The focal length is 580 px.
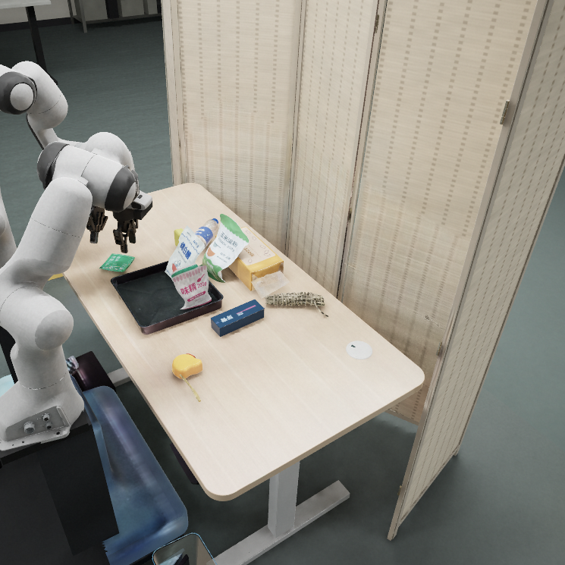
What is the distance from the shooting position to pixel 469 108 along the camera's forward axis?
163.8cm

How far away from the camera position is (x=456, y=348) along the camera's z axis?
1.571 m

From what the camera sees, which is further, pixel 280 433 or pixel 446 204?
pixel 446 204

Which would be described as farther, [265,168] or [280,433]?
[265,168]

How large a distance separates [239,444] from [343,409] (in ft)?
0.951

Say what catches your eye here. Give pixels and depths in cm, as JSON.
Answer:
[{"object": "white pink seasoning bag", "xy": [186, 279], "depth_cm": 175.8}, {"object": "white cable grommet cover", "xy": [357, 346], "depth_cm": 170.8}, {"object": "green tea packet", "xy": [120, 259], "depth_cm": 200.4}, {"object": "white blue sugar bag", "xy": [180, 260], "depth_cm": 187.5}, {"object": "black tray", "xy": [143, 296], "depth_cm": 185.6}]

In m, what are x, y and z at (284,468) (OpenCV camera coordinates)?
(0.004, 0.447, 1.390)

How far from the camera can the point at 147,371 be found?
5.259ft

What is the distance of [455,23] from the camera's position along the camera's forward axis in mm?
1548

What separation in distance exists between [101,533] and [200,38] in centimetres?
173.6

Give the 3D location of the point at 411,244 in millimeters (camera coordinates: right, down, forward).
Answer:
(438, -129, 1963)

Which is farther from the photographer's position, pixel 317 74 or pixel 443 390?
pixel 317 74

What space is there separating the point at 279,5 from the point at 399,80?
2.067 feet

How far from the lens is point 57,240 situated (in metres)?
1.199

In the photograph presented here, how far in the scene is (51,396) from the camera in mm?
1356

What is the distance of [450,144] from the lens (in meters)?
1.719

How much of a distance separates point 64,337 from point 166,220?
108.5 cm

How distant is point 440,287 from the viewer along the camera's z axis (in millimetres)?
1985
